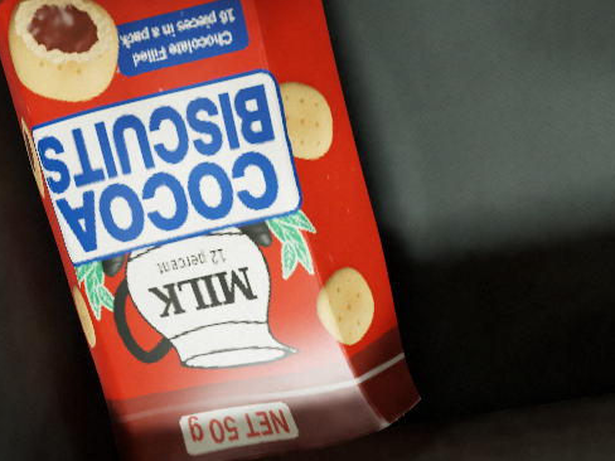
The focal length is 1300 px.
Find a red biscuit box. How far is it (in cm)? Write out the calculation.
Location: (300, 344)
Edges: (43, 203), (351, 125)
Size in the image = √((351 - 43)² + (203 - 125)²) = 318 px
Actual size ≈ 7.0 cm
Distance = focal length · actual size / size in the image = 1300 · 7.0 / 318 = 28.6 cm
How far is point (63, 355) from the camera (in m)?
0.313
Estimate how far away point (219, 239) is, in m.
0.277
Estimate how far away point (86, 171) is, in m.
0.277
